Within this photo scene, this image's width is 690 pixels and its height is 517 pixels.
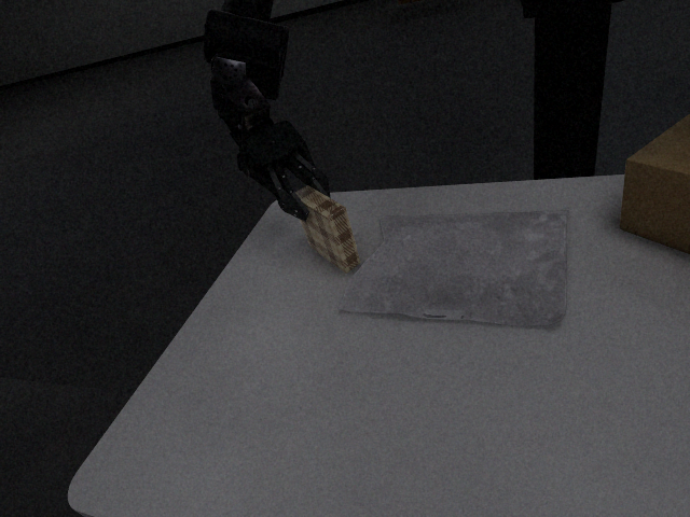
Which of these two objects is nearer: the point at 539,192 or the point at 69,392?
the point at 539,192

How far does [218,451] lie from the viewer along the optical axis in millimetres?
468

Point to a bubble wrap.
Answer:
[523, 247]

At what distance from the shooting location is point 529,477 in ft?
1.220

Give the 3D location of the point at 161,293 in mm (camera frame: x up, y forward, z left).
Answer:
(-174, 2172, 911)

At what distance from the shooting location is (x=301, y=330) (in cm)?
57.7

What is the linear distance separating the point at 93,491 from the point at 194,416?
122 mm

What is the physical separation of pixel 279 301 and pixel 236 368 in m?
0.120

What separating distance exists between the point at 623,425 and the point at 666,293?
0.178 metres

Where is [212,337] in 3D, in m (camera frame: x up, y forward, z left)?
(-0.110, 0.609, 0.184)

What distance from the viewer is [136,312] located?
2.095 metres

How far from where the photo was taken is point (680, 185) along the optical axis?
1.544 ft

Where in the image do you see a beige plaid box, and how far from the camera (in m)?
(323,231), 0.612 m

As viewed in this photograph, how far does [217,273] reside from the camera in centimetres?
219.0

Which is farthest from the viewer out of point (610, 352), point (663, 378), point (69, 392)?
point (69, 392)

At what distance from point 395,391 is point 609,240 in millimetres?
340

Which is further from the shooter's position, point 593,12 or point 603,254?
point 593,12

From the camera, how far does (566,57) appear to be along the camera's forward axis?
3.282 ft

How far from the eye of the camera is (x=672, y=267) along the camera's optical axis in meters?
0.502
